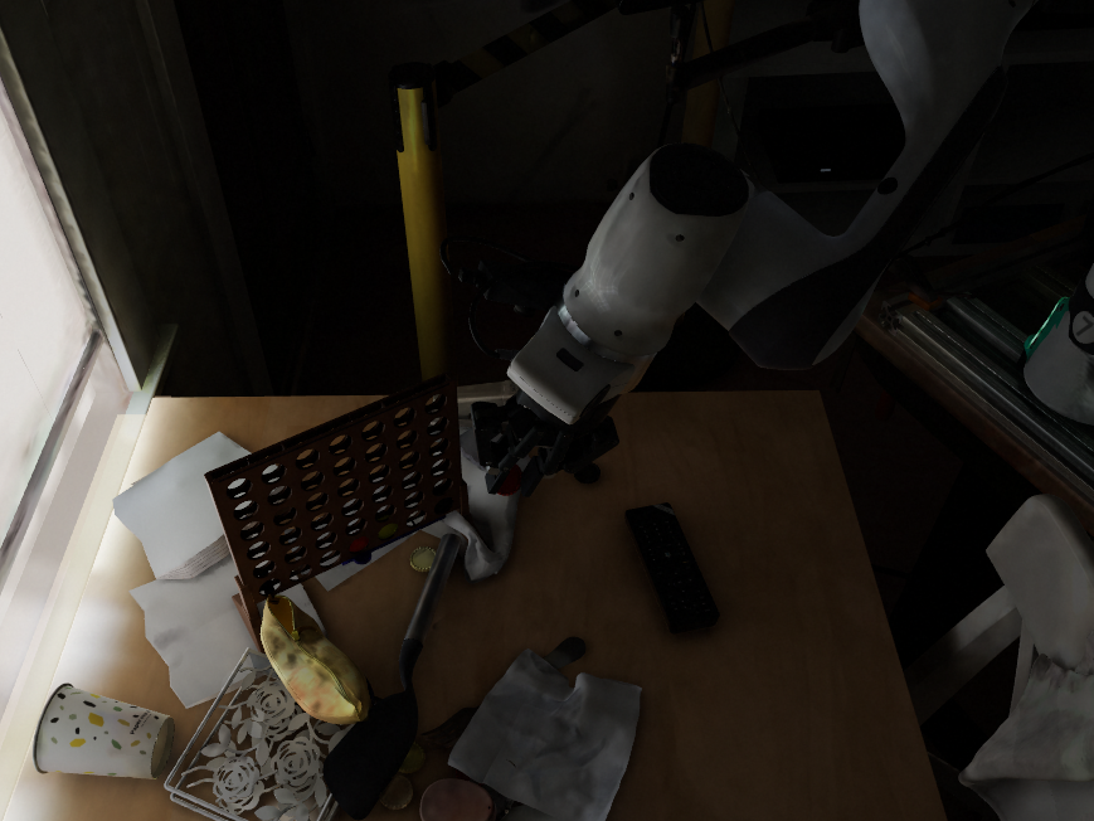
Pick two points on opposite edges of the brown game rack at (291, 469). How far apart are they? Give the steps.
Actual size ≈ 25.9 cm
Edges: (234, 563), (461, 467)
Size in pixels = √((461 − 234)² + (563 − 467)²) = 246 px
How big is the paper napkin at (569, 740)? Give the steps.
Actual size ≈ 15.0 cm
Edges: (481, 704), (626, 764)
Size in pixels = √((626 − 481)² + (764 − 704)²) = 157 px
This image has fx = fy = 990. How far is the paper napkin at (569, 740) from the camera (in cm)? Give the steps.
Depth = focal length × actual size ÷ size in pixels = 990 × 15.0 ÷ 157 = 94.6 cm
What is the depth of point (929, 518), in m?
2.045
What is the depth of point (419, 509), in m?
1.078
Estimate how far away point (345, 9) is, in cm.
251.1
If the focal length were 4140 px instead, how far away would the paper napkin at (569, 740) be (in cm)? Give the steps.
Depth = focal length × actual size ÷ size in pixels = 4140 × 15.0 ÷ 157 = 395.5 cm
